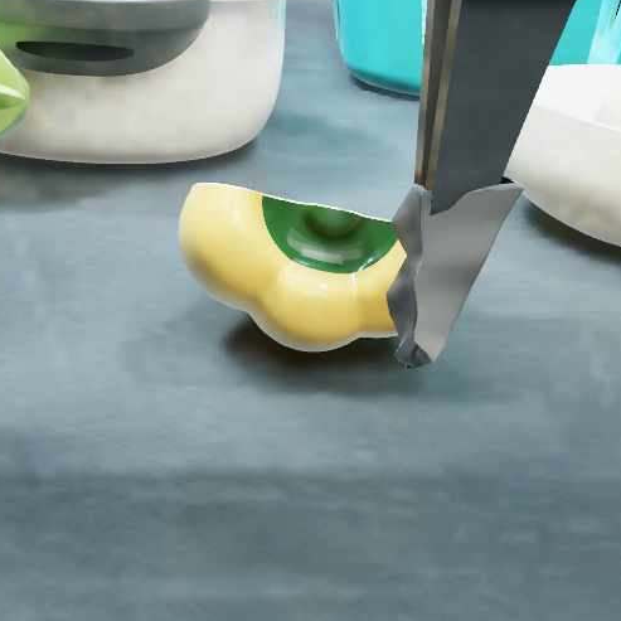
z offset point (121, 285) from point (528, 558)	9.8 centimeters.
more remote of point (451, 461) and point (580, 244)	Point (580, 244).
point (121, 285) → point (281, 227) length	5.3 centimeters.
